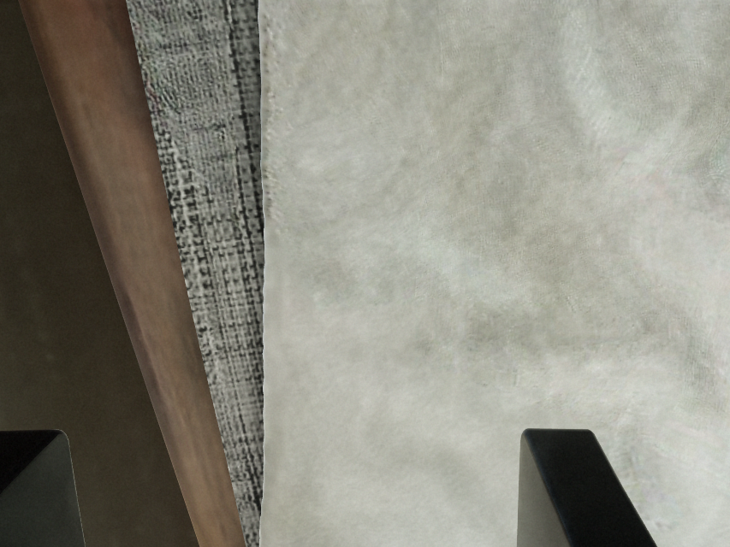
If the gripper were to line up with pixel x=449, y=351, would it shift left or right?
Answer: right
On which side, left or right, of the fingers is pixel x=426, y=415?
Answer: right
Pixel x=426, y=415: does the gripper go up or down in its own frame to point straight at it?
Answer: down
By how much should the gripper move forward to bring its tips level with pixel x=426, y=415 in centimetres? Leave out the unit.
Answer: 12.5
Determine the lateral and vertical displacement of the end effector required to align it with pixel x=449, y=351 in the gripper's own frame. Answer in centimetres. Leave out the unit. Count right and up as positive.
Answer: (2.7, -3.8)
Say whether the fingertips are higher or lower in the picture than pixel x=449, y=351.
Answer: lower
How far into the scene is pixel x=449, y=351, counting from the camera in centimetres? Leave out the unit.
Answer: 20.7
